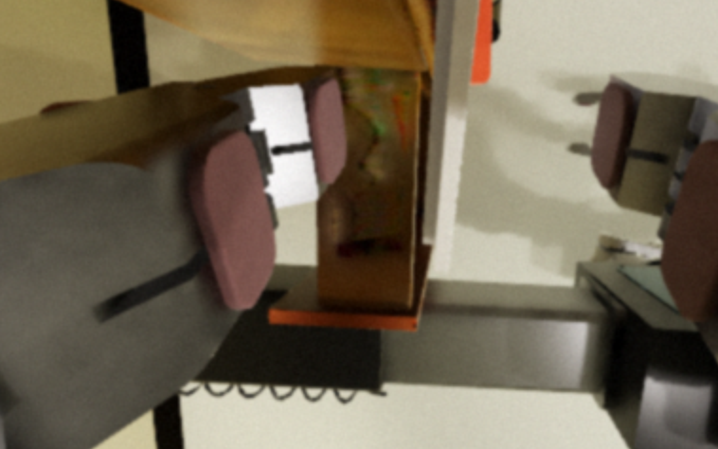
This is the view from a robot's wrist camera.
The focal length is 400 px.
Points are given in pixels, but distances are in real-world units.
The distance separating the spot at x=696, y=309 and the spot at x=254, y=141 is roughly ninety-eight millimetres.
Measured from the camera, the spot at x=402, y=343 is five hundred thirty-three millimetres away.
In this image, the depth of the spot at x=254, y=141 is roughly one hundred three millimetres.
The image puts the spot at x=696, y=309 at a depth of fifty-three millimetres.
The image puts the spot at x=449, y=133 at a depth of one hundred twenty millimetres.
